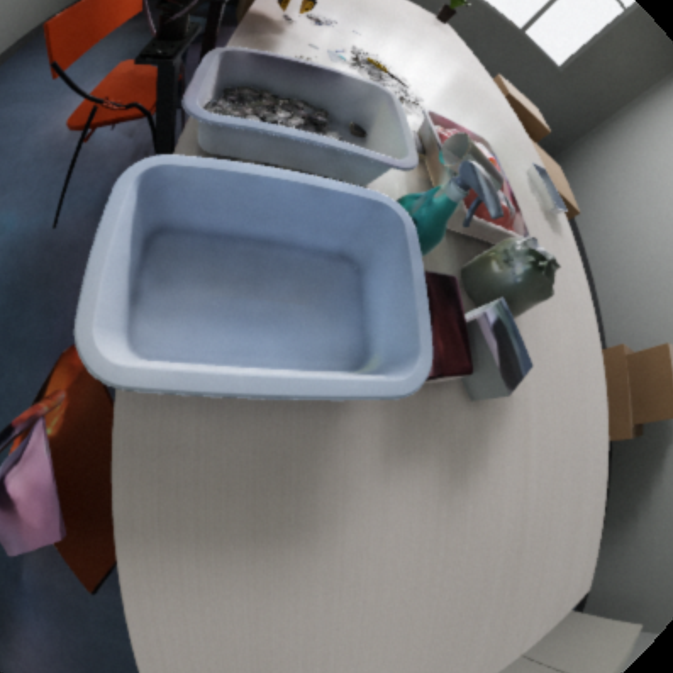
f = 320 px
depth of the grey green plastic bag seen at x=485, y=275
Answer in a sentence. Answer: I'd say 0.477 metres.
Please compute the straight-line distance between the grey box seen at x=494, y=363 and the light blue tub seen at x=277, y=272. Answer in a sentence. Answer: My estimate is 0.309 metres.
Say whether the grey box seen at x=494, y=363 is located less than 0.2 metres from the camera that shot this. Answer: Nope
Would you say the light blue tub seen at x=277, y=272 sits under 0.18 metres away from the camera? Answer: Nope
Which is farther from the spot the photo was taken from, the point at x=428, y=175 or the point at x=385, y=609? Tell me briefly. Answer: Looks like the point at x=428, y=175.
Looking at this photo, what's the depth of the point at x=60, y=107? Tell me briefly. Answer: Depth: 0.884 metres.
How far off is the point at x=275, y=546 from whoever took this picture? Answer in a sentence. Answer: The point at x=275, y=546 sits about 0.296 metres away.
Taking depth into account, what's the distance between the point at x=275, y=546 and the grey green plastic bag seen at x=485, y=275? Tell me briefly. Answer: Around 0.488 metres.
